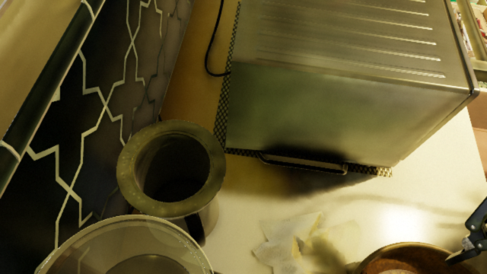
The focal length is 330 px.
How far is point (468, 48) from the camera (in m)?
1.07
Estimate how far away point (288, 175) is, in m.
0.60
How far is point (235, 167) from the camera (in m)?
0.60
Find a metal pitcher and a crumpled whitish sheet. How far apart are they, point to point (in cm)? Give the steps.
Metal pitcher: at (156, 183), depth ≈ 53.0 cm
Crumpled whitish sheet: at (330, 256), depth ≈ 52.8 cm
Offset across the image ≈ 30.4 cm
Depth offset = 53.0 - 52.8 = 0.2 cm
Distance = √(offset across the image² + depth offset²) = √(30.4² + 0.2²) = 30.4 cm
